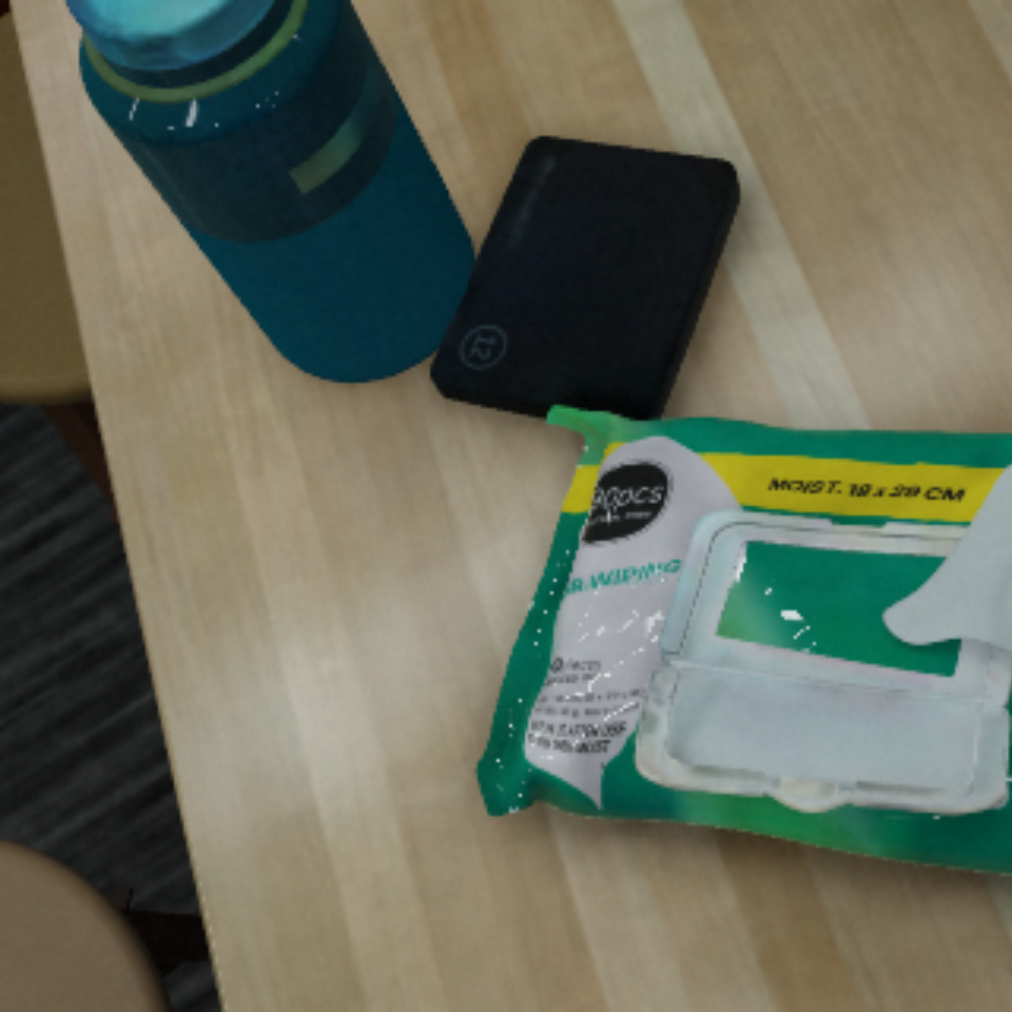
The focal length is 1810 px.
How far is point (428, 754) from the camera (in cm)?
65.8
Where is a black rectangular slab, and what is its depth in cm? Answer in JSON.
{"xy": [634, 289], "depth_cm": 69.6}
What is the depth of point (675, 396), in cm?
69.6
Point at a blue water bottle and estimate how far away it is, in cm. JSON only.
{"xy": [317, 245], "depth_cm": 63.3}
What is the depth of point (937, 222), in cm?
70.3
